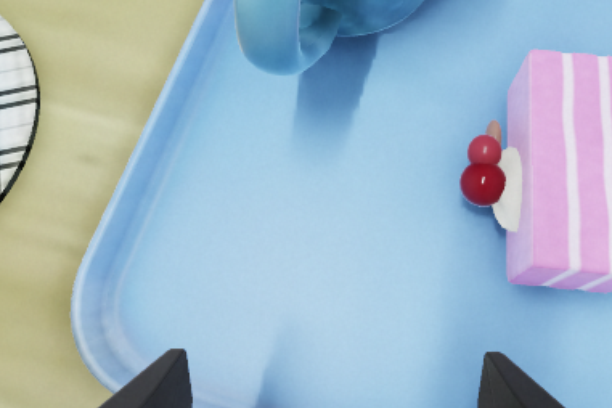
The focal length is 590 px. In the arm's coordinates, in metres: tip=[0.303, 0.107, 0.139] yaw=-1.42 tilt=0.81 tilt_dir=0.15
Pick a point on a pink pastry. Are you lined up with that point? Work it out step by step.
Pink pastry: at (591, 151)
Where the gripper would land if it went straight down: (337, 382)
Gap right in the picture ~ 0.069 m
Gap up in the picture ~ 0.058 m
Picture right, in the arm's axes = (cos(yaw), sin(yaw)) = (cos(-1.42), sin(-1.42)) = (0.150, -0.989)
Picture up, in the arm's axes = (-sin(yaw), cos(yaw)) = (0.989, 0.150)
Move = gap right * picture right + gap up * picture up = 0.069 * (0.150, -0.989) + 0.058 * (0.989, 0.150) = (0.068, -0.060) m
New position = tip + move = (0.303, 0.107) + (0.068, -0.060) = (0.371, 0.047) m
Length of the move = sqrt(0.068**2 + (-0.060)**2) = 0.091 m
Lined up (within 0.02 m)? 0.091 >= 0.02, so no
